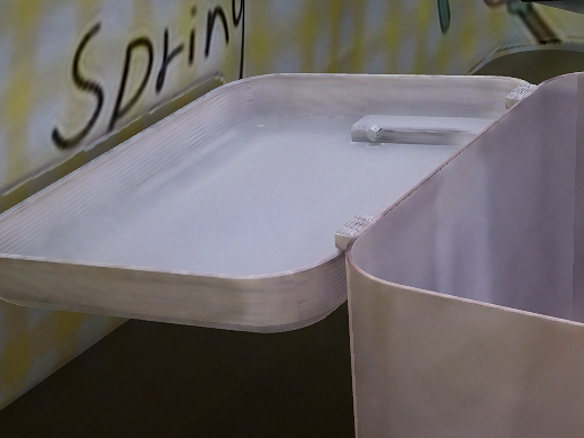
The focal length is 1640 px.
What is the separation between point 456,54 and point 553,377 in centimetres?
59.4

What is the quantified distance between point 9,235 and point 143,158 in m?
0.09

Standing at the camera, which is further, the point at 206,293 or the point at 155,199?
the point at 155,199

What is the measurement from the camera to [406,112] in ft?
2.44

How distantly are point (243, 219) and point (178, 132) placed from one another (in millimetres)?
86

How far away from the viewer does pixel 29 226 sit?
0.65 m

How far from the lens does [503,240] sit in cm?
66.5

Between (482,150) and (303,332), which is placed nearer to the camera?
(482,150)

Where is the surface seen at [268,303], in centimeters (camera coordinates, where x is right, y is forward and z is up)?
(-0.8, 55.0, -2.8)

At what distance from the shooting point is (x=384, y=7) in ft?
3.12

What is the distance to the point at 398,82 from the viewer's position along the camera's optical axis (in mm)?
743

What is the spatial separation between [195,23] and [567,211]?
189mm

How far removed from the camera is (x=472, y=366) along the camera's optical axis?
0.51 meters

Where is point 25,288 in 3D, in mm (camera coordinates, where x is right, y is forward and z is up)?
(-98, 603, -26)

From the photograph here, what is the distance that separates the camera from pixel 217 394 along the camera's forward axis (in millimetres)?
718

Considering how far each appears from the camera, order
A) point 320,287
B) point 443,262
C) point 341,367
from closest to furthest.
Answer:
point 320,287 < point 443,262 < point 341,367

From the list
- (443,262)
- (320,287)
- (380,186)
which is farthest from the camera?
(380,186)

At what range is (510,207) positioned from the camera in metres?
0.67

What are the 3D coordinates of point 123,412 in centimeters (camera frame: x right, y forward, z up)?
(-7.3, 70.7, -8.4)

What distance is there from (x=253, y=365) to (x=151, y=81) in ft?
0.45

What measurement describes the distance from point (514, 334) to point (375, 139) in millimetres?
244

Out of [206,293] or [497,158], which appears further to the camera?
[497,158]

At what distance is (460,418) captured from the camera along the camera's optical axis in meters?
0.52
